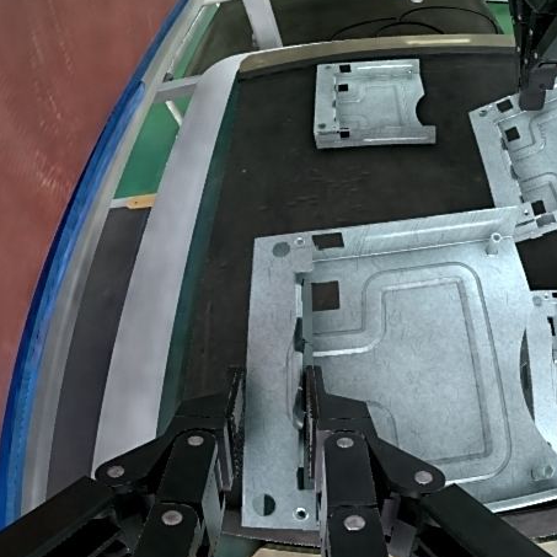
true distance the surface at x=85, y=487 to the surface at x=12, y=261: 6.6 cm.
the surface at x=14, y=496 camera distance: 9.3 cm.
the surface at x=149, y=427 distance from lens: 33.6 cm.
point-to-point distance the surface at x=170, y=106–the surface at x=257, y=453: 127.3 cm.
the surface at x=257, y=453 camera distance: 12.2 cm.
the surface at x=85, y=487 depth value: 6.8 cm.
